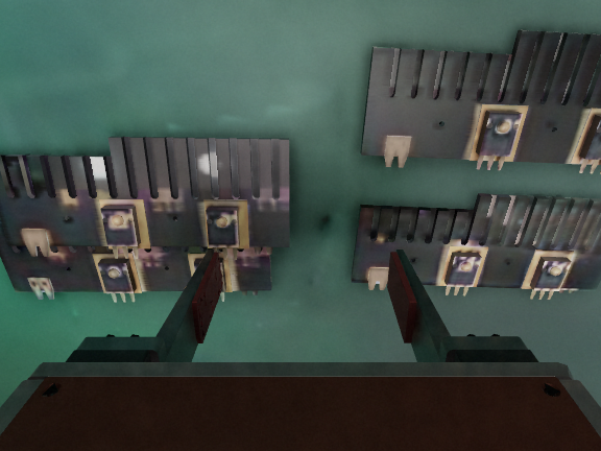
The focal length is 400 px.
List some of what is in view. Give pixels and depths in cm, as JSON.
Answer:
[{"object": "finished black heat sink", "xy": [522, 94], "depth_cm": 19.2}]

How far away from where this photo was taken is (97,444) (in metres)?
0.09

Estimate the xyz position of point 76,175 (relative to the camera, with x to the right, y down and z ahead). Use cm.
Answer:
(-11.4, -2.5, 20.8)

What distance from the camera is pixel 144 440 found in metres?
0.09

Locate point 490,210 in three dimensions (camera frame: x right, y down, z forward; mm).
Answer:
(106, -9, 222)

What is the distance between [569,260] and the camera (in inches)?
9.01

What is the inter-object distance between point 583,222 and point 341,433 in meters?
0.20

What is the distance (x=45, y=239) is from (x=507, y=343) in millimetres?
225

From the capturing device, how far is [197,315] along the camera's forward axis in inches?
6.43

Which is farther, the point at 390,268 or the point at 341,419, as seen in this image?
the point at 390,268

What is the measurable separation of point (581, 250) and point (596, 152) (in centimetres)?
6.3

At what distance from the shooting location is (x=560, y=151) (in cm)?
20.2

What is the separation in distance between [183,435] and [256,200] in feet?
0.44

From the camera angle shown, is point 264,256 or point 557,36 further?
point 264,256

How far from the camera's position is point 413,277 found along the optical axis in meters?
0.17

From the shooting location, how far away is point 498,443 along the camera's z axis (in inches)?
3.58

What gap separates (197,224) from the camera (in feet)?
0.71

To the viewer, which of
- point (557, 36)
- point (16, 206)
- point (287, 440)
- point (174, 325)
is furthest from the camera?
point (16, 206)
